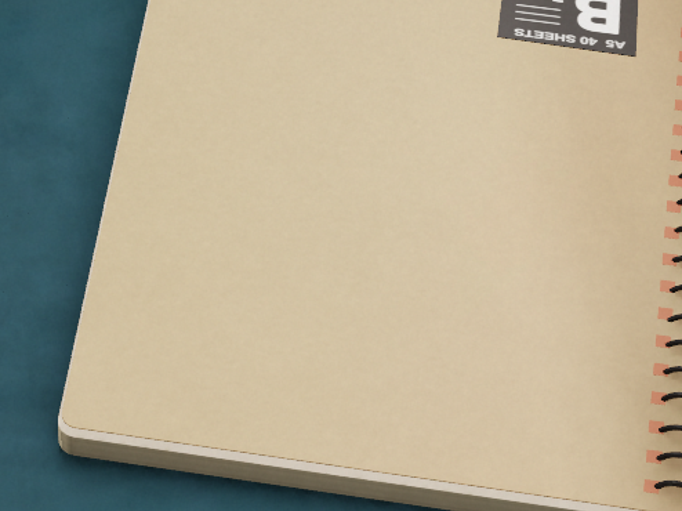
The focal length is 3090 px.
How far away from the viewer does the brown spiral notebook at (x=525, y=235) sit, in meters?

~0.760m

Say whether the spot at pixel (x=90, y=134) is located less than 0.3m from the camera that shot this.

nope

camera to the spot at pixel (x=467, y=47) distance pls
In meters, please.

~0.798m

For this image, determine the depth of the spot at pixel (x=505, y=94). In meters, please.

~0.789m

Distance between the spot at pixel (x=90, y=134) and the brown spiral notebook at (x=525, y=235) please
In meters, please.

~0.115m

Distance of the spot at pixel (x=133, y=463) from the lens, in meters?

~0.722m

Guess how far the spot at pixel (x=106, y=348) is from the lens. In meters, please.

~0.733m

distance from camera to the spot at pixel (x=26, y=287), in meters?

~0.755m

